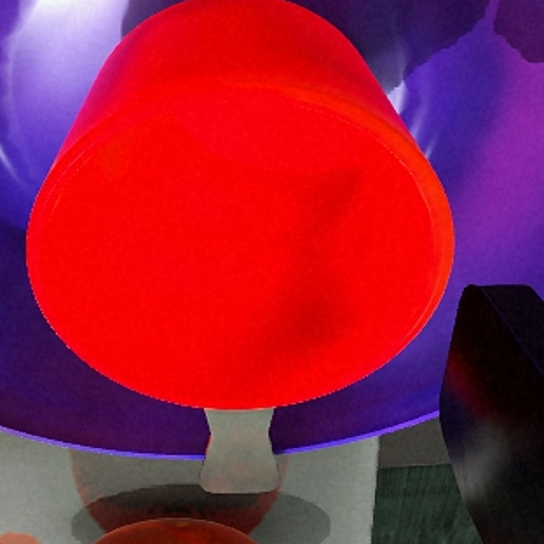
distance camera the surface at (x=213, y=306)
Roughly is fine. Tell me briefly.
=> Its depth is about 11 cm.
distance camera the surface at (x=21, y=264)
Roughly is fine. Tell me briefly.
=> Its depth is about 14 cm.
distance camera the surface at (x=199, y=450)
Roughly is fine. Tell me briefly.
=> Its depth is about 15 cm.
distance camera the surface at (x=88, y=121)
Roughly is fine. Tell me briefly.
=> Its depth is about 7 cm.
